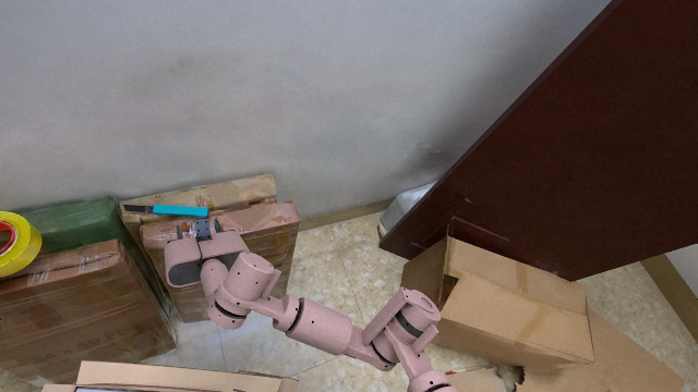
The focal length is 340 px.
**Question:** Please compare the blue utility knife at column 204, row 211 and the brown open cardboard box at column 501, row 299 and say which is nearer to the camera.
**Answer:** blue utility knife

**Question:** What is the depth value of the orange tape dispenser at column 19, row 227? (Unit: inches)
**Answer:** 28

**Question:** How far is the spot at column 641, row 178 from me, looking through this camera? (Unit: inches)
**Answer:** 36

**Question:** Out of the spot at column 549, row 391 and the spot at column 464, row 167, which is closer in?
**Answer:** spot at column 464, row 167

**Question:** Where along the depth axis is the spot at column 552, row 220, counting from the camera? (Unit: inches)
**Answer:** 46

